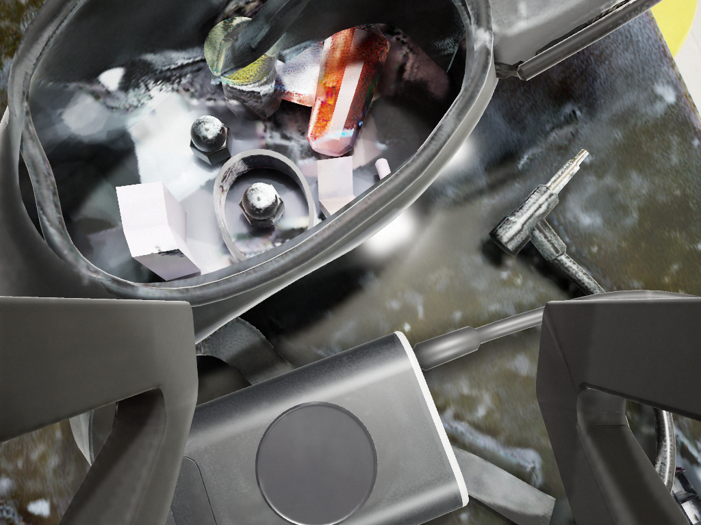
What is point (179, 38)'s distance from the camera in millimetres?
277

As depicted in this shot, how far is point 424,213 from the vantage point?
0.31 m

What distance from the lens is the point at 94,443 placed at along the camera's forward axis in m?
0.28

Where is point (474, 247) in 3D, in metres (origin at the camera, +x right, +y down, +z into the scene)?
(0.063, -0.008, 0.308)

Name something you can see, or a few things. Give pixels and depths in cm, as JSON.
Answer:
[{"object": "cap nut", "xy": [209, 132], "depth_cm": 27.7}]

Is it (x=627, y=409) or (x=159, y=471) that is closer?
(x=159, y=471)

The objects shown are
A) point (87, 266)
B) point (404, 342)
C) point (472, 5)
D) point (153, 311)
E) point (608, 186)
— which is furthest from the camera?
point (608, 186)

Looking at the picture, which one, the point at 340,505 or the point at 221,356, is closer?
the point at 340,505

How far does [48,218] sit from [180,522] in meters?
0.13

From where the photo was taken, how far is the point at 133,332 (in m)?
0.06

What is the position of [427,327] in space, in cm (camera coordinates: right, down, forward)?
(3.8, 3.2, 29.8)

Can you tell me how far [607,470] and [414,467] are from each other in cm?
18.6

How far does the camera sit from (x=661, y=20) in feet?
2.24

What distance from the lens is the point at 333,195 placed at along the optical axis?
11.30 inches

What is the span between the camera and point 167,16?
0.26m

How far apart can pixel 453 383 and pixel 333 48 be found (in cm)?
17.5

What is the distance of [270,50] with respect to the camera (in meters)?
0.26

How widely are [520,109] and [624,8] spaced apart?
9.8cm
